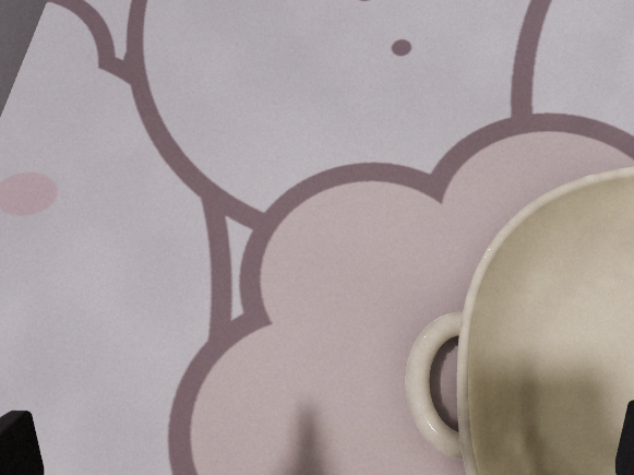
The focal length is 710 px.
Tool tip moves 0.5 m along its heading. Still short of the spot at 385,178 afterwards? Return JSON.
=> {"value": false}
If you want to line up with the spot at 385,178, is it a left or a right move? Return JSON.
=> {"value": "right"}
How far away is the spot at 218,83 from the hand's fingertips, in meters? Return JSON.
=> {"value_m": 0.287}
